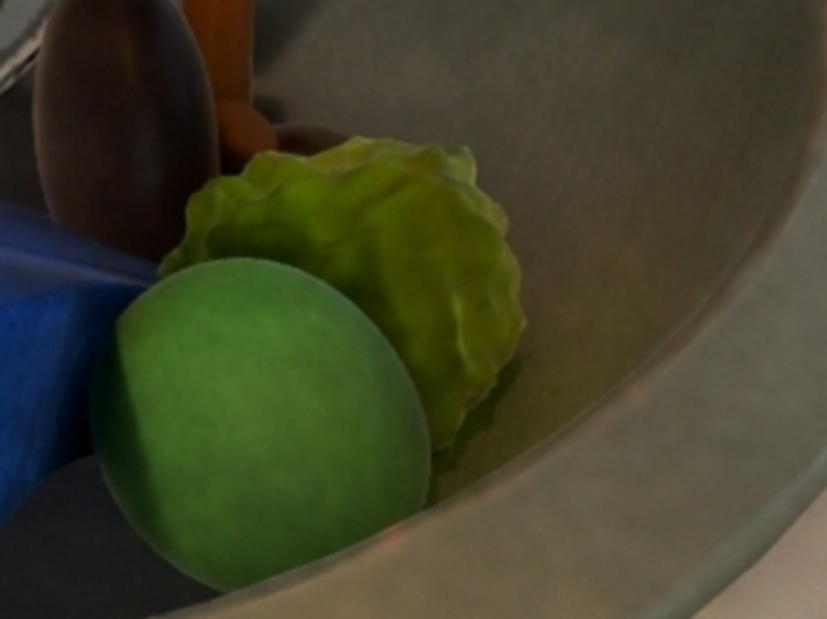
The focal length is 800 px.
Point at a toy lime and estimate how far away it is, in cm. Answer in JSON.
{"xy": [233, 399], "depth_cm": 6.3}
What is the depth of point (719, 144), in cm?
8.4
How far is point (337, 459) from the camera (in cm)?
6.6
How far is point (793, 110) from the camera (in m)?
0.066
